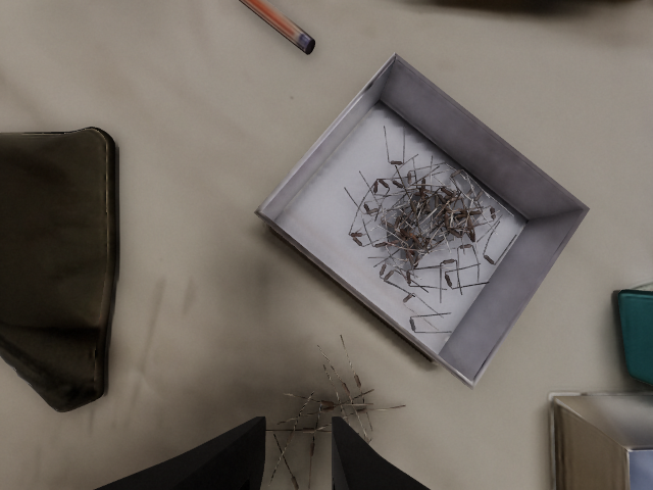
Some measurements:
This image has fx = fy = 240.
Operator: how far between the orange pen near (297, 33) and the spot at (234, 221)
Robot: 124 mm
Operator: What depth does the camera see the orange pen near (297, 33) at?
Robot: 147 mm
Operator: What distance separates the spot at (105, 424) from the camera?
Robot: 134 mm
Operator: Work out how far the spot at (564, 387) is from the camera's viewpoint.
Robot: 142 mm
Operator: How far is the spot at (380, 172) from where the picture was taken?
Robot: 147 mm
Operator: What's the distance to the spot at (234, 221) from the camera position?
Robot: 146 mm
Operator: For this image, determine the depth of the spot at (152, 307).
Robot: 140 mm
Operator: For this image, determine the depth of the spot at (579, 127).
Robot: 157 mm
